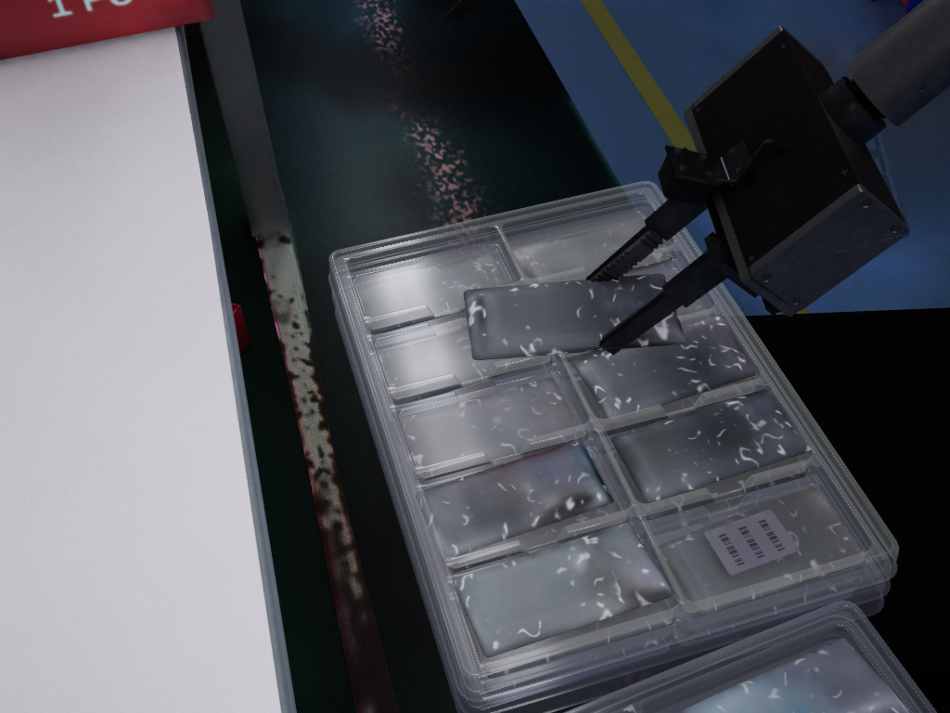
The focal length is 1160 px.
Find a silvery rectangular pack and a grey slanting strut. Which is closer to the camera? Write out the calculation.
Silvery rectangular pack: at (528, 489), depth ≈ 79.3 cm
Grey slanting strut: at (255, 144), depth ≈ 102.1 cm
Compare the depths: 79.3 < 102.1
Closer to the camera: silvery rectangular pack
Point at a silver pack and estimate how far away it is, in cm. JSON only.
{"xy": [590, 314], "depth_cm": 71.7}
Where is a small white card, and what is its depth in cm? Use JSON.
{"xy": [757, 534], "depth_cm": 77.4}
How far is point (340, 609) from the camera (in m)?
0.80
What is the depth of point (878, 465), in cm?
130.7
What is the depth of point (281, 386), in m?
0.95
